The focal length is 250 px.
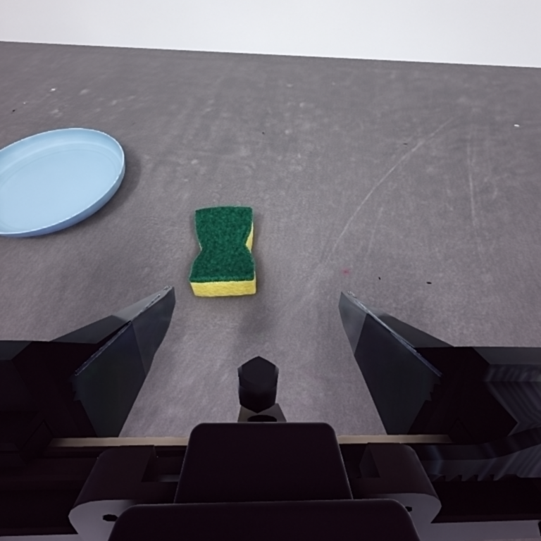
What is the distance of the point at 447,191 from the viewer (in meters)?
0.335

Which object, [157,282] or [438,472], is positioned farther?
[157,282]

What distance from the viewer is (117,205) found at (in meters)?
0.331

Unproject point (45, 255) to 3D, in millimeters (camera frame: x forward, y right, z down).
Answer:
(293, -264, -18)

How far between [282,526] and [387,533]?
0.011 meters

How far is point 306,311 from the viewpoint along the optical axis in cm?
25.5

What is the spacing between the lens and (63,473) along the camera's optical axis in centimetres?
5.8

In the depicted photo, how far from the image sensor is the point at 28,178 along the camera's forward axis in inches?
13.85

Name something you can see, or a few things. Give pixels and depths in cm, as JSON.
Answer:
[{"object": "blue plate", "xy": [72, 168], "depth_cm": 36.1}]

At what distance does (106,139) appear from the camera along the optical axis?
37.0cm

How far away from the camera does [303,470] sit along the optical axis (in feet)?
0.116

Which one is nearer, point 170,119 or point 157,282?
point 157,282

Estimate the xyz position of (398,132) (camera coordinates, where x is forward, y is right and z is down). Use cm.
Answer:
(40.1, 20.5, -22.2)

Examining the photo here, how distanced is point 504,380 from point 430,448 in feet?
0.090

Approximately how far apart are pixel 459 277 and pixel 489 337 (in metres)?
0.065

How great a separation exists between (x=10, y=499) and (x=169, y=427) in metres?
0.172

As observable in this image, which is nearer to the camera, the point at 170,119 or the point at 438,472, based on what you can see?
the point at 438,472

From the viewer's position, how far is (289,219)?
12.40 inches
